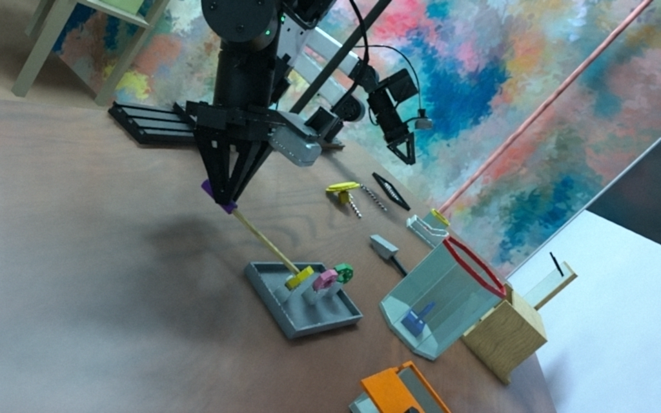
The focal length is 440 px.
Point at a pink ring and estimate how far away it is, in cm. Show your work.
Pixel: (332, 275)
Endpoints: (315, 290), (334, 271)
Apparent span = √((334 - 315)² + (290 - 271)²) = 27 px
True span ≈ 3.1 cm
Distance from the camera = focal length × true span / apparent span = 440 × 3.1 / 27 = 50.5 cm
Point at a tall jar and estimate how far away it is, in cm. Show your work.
Pixel: (430, 302)
Endpoints: (411, 270), (469, 328)
Apparent span = √((469 - 411)² + (328 - 270)²) = 82 px
True span ≈ 10.7 cm
Distance from the camera = focal length × true span / apparent span = 440 × 10.7 / 82 = 57.4 cm
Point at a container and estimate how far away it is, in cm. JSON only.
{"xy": [418, 225], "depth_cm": 115.5}
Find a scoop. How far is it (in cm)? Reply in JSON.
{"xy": [386, 252], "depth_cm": 80.8}
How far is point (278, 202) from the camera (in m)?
0.680
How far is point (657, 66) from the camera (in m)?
1.558
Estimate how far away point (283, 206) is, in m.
0.680
